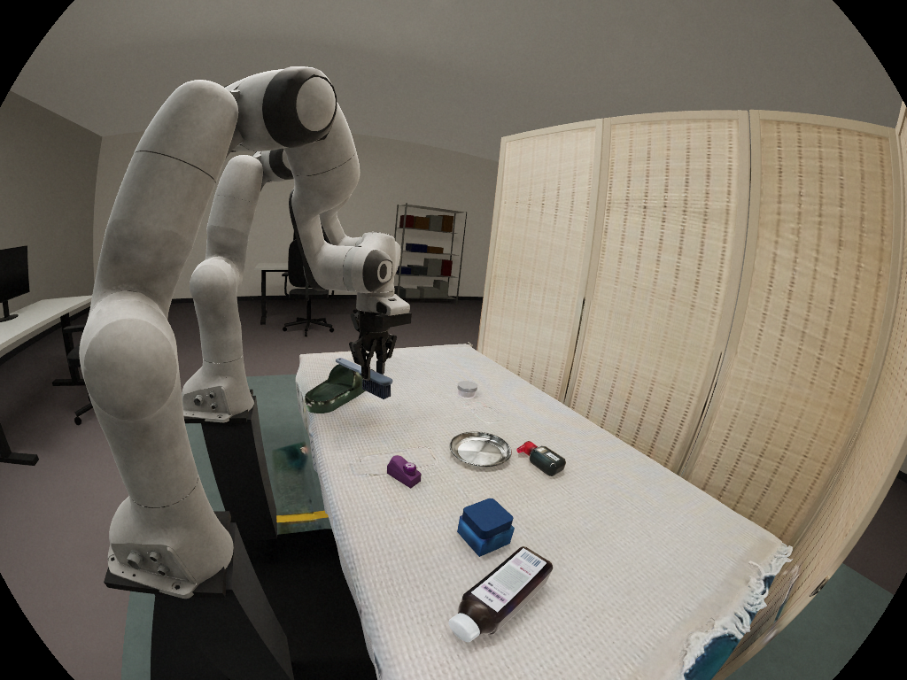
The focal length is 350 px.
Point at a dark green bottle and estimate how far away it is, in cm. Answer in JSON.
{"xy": [554, 461], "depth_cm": 69.7}
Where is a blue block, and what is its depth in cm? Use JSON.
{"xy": [486, 516], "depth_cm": 49.6}
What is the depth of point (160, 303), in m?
0.30
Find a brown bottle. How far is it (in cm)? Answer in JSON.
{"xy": [507, 594], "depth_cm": 35.4}
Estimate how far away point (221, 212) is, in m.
0.62
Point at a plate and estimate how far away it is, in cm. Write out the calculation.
Location: (474, 442)
Edge pixels: (450, 444), (511, 454)
Span in pixels = √((511 - 450)² + (454 - 444)²) = 62 px
Actual span ≈ 14.1 cm
Distance from the camera = focal length · actual span / span in pixels = 350 · 14.1 / 62 = 79.6 cm
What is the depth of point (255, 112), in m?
0.29
